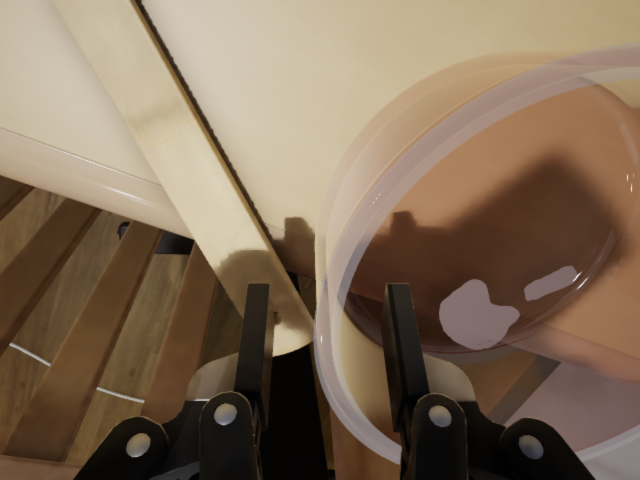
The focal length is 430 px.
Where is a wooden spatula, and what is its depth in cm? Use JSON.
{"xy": [183, 144], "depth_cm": 15.0}
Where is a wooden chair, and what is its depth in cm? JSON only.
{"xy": [67, 406], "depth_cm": 19.1}
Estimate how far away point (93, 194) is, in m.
0.166
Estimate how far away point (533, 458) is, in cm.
9.2
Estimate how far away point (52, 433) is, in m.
0.180
